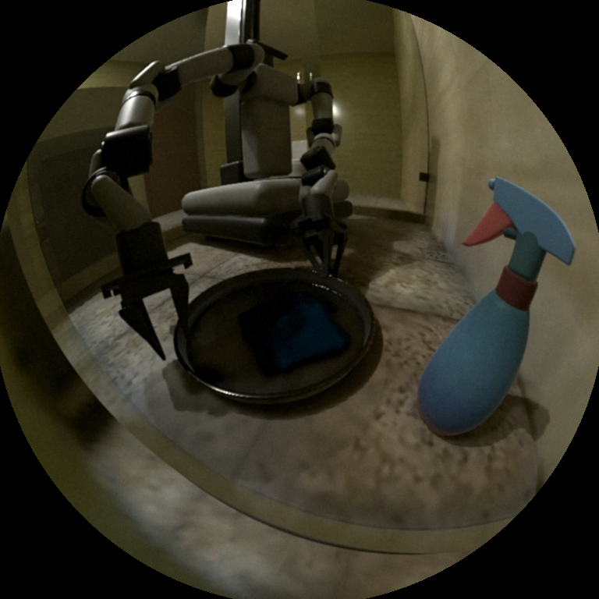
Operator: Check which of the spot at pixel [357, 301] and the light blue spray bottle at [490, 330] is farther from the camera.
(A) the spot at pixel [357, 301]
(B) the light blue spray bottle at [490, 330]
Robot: (A) the spot at pixel [357, 301]
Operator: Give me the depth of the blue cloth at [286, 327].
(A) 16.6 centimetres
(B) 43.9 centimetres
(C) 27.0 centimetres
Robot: (C) 27.0 centimetres
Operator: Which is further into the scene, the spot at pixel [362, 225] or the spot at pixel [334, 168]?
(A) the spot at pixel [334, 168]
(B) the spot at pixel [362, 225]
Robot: (B) the spot at pixel [362, 225]
